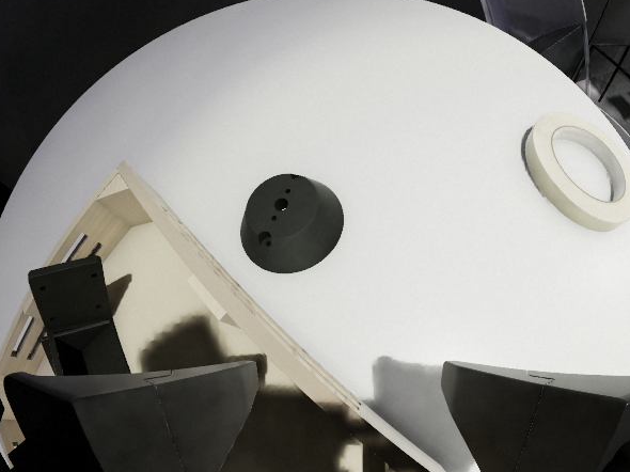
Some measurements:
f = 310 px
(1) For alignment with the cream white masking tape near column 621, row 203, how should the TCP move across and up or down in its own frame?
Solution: Right by 21.6 cm, up by 7.6 cm.
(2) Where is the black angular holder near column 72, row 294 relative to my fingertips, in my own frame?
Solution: Left by 18.5 cm, up by 1.3 cm, forward by 4.7 cm.
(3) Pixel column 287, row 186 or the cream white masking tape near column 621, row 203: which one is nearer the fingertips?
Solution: Pixel column 287, row 186.
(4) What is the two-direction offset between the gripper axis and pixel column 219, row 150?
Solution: Left by 11.3 cm, up by 11.5 cm.
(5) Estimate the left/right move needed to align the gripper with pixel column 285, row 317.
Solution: Left by 4.0 cm.
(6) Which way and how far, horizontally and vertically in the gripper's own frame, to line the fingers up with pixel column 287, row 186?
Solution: Left by 4.0 cm, up by 7.3 cm.
